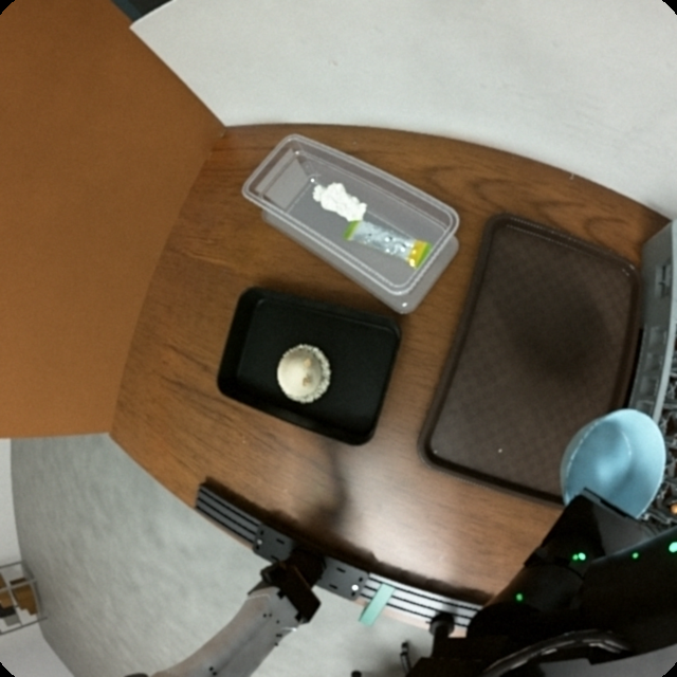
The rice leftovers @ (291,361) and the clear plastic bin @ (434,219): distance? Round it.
12 in or so.

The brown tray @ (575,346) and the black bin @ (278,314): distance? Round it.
19 in or so.

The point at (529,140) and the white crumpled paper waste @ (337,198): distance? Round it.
14 in or so.

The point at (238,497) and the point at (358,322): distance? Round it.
15 in or so.

